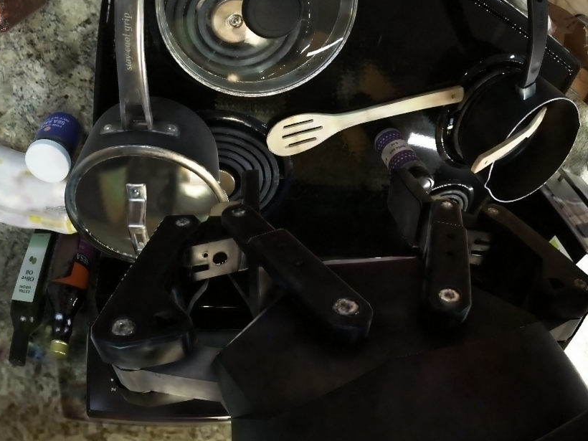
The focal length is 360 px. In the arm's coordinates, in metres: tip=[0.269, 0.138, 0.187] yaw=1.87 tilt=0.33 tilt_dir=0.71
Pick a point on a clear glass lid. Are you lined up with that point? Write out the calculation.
Clear glass lid: at (251, 33)
Going straight down, the gripper lands at: (262, 40)
Offset right in the picture: about -0.011 m
Offset up in the picture: about 0.009 m
Picture right, in the arm's axes = (cos(yaw), sin(yaw)) = (cos(1.87), sin(1.87)) = (-0.295, 0.956)
Picture up, in the arm's axes = (-sin(yaw), cos(yaw)) = (-0.956, -0.295)
Move = offset right * picture right + offset up * picture up = -0.011 * (-0.295, 0.956) + 0.009 * (-0.956, -0.295) = (-0.005, -0.013) m
New position = tip + move = (0.269, 0.138) + (-0.005, -0.013) = (0.264, 0.125) m
Distance to move = sqrt((-0.005)^2 + (-0.013)^2) = 0.014 m
Lined up (within 0.02 m)? 0.014 < 0.02, so yes
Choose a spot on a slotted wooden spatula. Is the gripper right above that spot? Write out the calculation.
Slotted wooden spatula: at (352, 118)
Going straight down, the gripper lands at: (262, 40)
Offset right in the picture: about 0.129 m
Offset up in the picture: about -0.133 m
Picture right, in the arm's axes = (cos(yaw), sin(yaw)) = (cos(1.87), sin(1.87)) = (-0.295, 0.956)
Picture up, in the arm's axes = (-sin(yaw), cos(yaw)) = (-0.956, -0.295)
Move = offset right * picture right + offset up * picture up = 0.129 * (-0.295, 0.956) + (-0.133) * (-0.956, -0.295) = (0.089, 0.163) m
New position = tip + move = (0.269, 0.138) + (0.089, 0.163) = (0.358, 0.301) m
Distance to move = sqrt(0.089^2 + 0.163^2) = 0.186 m
Lined up (within 0.02 m)? 0.186 >= 0.02, so no
